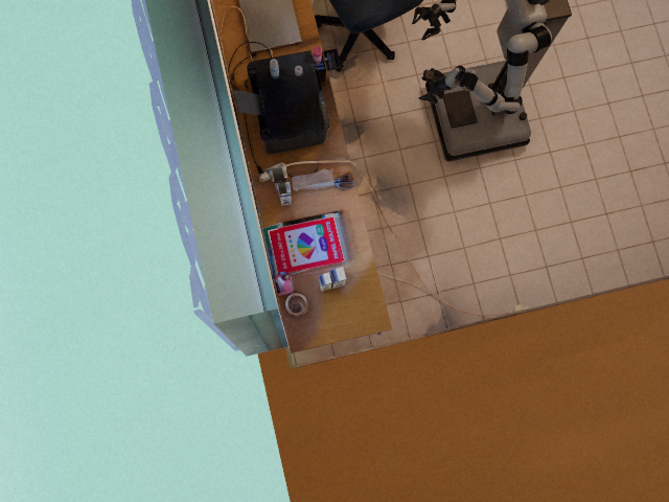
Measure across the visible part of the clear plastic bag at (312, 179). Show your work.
Physical span ≈ 18.3 cm
Edges: (292, 181), (333, 178)
Apparent span = √((333 − 292)² + (181 − 178)²) = 41 px
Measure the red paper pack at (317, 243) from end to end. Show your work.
Physical span ≈ 35.4 cm
Edges: (272, 253), (351, 236)
Apparent span = √((351 − 272)² + (253 − 236)²) = 81 px
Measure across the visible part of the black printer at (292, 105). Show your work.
Physical span ≈ 41.5 cm
Edges: (282, 55), (301, 148)
Apparent span = √((301 − 282)² + (148 − 55)²) = 95 px
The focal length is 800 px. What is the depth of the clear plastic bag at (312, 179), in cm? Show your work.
Distance from the camera = focal length × physical span ÷ apparent span = 800 × 18.3 ÷ 41 = 357.1 cm
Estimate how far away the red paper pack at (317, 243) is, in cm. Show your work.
Distance from the camera = focal length × physical span ÷ apparent span = 800 × 35.4 ÷ 81 = 349.6 cm
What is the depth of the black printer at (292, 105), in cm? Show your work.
Distance from the camera = focal length × physical span ÷ apparent span = 800 × 41.5 ÷ 95 = 349.5 cm
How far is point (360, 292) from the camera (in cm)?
349.1
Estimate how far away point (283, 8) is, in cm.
373.6
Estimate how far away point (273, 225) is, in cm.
353.5
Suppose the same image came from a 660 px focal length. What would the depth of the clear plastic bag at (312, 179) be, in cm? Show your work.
Distance from the camera = focal length × physical span ÷ apparent span = 660 × 18.3 ÷ 41 = 294.6 cm
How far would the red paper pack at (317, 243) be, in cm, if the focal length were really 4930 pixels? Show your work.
Distance from the camera = focal length × physical span ÷ apparent span = 4930 × 35.4 ÷ 81 = 2154.6 cm
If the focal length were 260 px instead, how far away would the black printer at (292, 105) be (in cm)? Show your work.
Distance from the camera = focal length × physical span ÷ apparent span = 260 × 41.5 ÷ 95 = 113.6 cm
